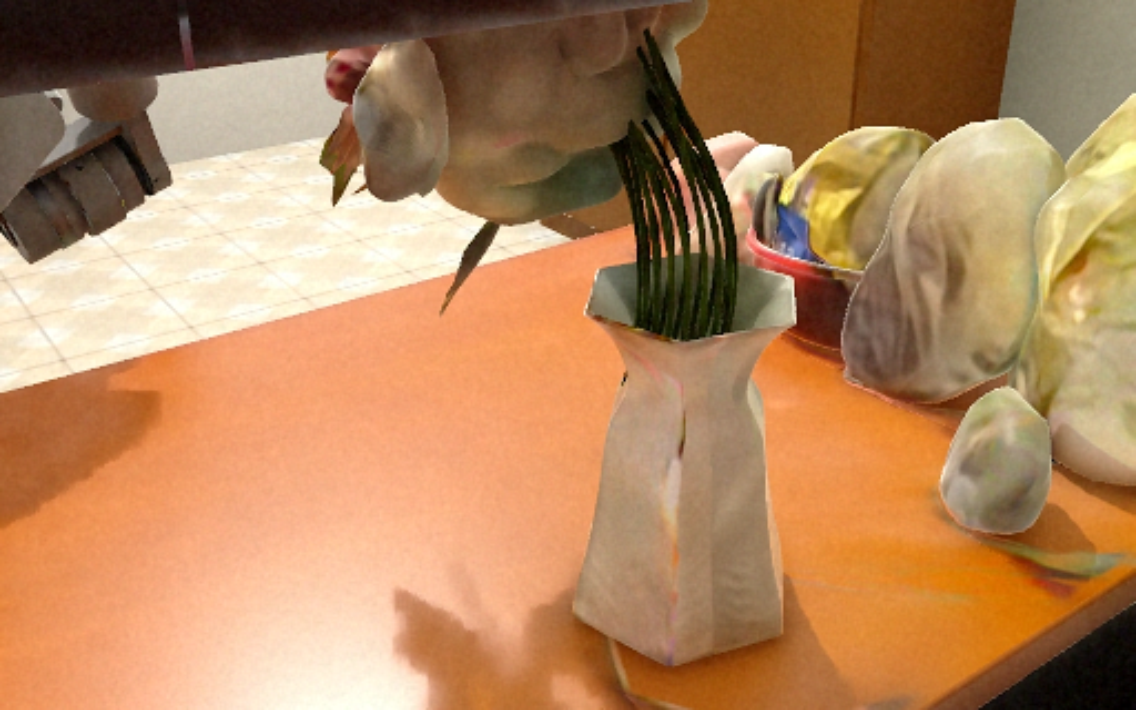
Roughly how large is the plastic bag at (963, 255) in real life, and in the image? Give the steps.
Real size ≈ 19.5 cm
Endpoints: (903, 401), (1019, 120)
Apparent size = √((1019 - 903)² + (401 - 120)²) = 304 px
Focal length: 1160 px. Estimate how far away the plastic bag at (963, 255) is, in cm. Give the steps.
Depth = focal length × real size / apparent size = 1160 × 19.5 / 304 = 74.4 cm
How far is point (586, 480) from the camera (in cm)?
69.0
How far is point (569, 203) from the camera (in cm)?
53.5
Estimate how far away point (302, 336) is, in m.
0.876
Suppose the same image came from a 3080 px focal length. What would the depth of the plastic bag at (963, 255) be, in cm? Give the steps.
Depth = focal length × real size / apparent size = 3080 × 19.5 / 304 = 197.6 cm
